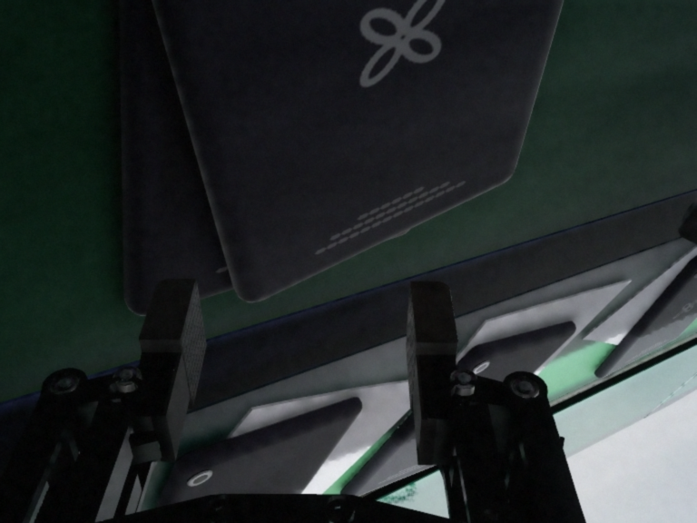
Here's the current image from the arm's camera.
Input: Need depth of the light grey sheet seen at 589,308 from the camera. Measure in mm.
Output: 578 millimetres.
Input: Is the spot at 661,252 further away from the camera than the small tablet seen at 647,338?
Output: No.
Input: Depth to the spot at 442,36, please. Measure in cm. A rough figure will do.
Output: 21 centimetres.
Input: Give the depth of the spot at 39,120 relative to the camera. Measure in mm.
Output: 188 millimetres.
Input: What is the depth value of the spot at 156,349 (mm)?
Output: 138 millimetres.
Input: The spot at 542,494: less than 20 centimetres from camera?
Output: Yes.
